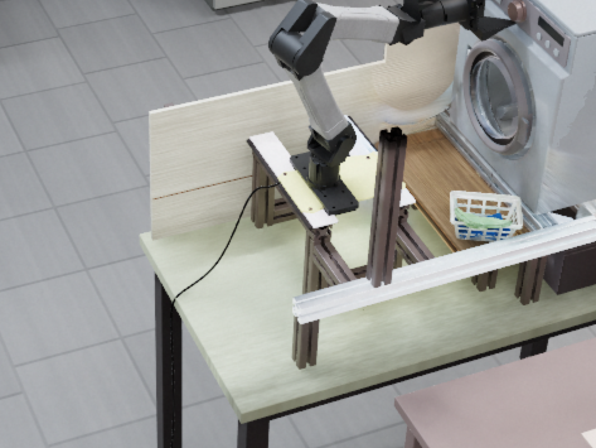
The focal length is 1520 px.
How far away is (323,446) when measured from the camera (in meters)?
3.879

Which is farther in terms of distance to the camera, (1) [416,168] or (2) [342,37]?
(1) [416,168]

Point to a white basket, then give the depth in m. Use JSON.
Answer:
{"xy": [458, 193], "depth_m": 3.200}

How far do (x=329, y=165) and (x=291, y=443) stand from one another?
42.25 inches

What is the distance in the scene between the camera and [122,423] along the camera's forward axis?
3.904 metres

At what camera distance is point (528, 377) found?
3.055 metres

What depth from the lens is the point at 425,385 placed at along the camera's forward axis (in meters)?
4.064

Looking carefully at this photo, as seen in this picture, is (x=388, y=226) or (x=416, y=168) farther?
(x=416, y=168)

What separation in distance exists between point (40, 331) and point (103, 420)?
15.07 inches

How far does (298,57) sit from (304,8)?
0.330 ft

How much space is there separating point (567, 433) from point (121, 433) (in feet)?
4.426

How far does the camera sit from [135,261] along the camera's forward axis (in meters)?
4.395

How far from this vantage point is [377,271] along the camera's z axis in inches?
116.66

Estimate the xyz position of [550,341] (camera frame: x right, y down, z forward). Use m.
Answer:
(0.691, 0.321, 4.220)

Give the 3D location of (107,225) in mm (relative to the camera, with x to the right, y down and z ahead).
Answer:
(-567, 4, 4517)

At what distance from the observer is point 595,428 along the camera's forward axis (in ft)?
9.702

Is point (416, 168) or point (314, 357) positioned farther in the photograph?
point (416, 168)

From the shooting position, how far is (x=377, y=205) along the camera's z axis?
9.468 feet
